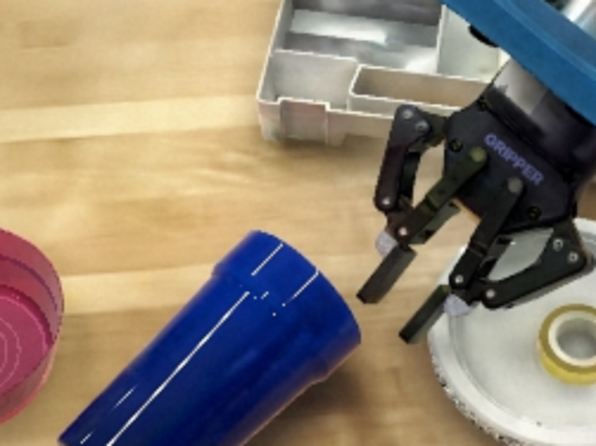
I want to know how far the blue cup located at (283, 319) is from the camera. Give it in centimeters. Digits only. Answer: 72.9
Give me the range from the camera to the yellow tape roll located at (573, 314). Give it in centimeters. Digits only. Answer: 78.9
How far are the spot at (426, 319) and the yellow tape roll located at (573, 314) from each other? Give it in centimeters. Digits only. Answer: 10.2
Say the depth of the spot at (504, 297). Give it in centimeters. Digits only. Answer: 71.9
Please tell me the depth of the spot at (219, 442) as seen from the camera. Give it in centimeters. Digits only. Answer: 72.2
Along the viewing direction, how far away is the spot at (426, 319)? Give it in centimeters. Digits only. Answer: 73.8
